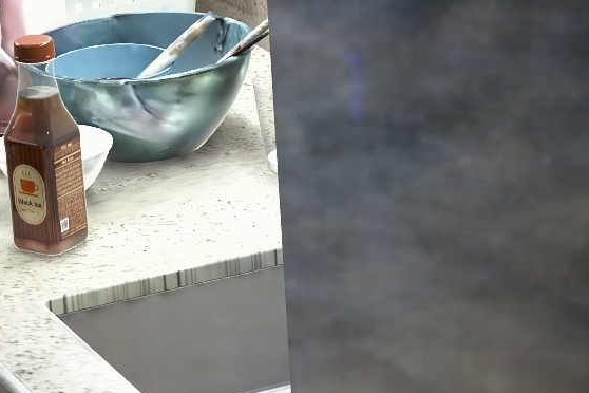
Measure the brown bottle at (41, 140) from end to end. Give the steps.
Physical size ≈ 19.5 cm
Endpoints: (34, 63), (53, 255)
Apparent size = √((53 − 34)² + (255 − 63)²) = 193 px
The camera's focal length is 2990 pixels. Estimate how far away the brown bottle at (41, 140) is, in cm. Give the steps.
Depth = focal length × physical size / apparent size = 2990 × 19.5 / 193 = 302.1 cm
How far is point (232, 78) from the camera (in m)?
3.20
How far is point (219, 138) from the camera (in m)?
3.29
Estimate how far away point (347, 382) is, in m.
1.73
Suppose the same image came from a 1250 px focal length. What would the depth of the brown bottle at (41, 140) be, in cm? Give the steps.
Depth = focal length × physical size / apparent size = 1250 × 19.5 / 193 = 126.3 cm
